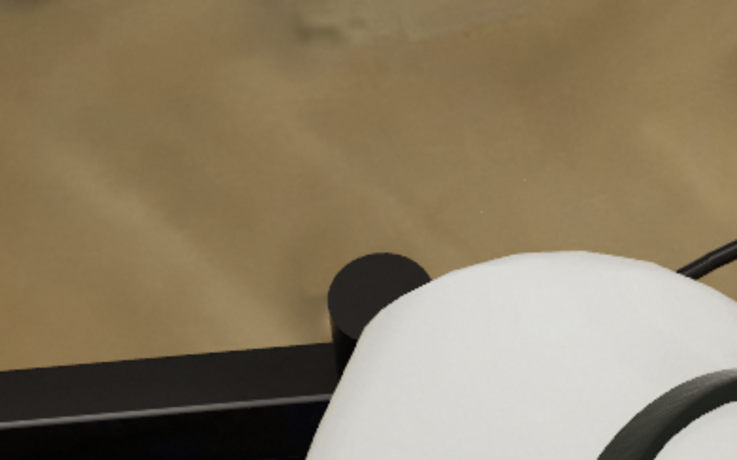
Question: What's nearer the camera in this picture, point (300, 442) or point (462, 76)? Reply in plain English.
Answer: Of point (462, 76) and point (300, 442), the one nearer the lens is point (300, 442).

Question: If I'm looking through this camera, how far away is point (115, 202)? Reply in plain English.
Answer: The depth at point (115, 202) is 2.44m.

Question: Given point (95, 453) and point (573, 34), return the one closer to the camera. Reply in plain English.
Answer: Between point (95, 453) and point (573, 34), the one more in the foreground is point (95, 453).

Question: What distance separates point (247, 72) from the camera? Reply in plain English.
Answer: The range from the camera to point (247, 72) is 2.48m.

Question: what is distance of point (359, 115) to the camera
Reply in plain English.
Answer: Seen from the camera, point (359, 115) lies at a depth of 2.46m.

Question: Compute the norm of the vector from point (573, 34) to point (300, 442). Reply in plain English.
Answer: The distance from point (573, 34) to point (300, 442) is 1.36m.

